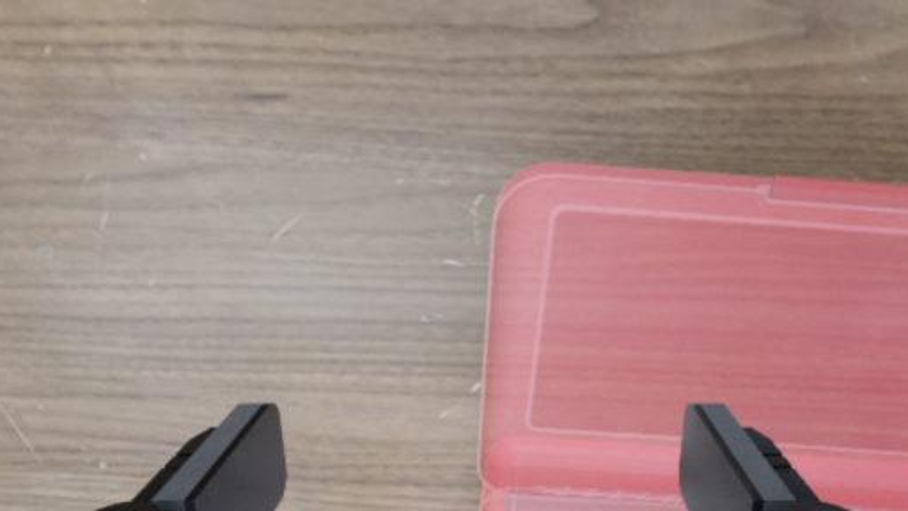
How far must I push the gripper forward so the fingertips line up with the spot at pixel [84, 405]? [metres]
0.12 metres.
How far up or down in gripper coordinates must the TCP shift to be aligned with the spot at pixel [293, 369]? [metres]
Down: 0.03 metres.
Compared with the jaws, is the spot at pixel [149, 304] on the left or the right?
Left.
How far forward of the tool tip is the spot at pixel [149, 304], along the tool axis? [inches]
4 inches.
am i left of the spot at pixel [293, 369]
No.
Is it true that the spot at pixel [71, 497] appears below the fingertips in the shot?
Yes.
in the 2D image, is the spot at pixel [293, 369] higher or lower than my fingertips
Higher.
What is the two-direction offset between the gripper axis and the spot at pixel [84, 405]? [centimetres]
Left: 17 centimetres, then down: 5 centimetres.
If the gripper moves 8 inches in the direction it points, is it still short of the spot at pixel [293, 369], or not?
No.
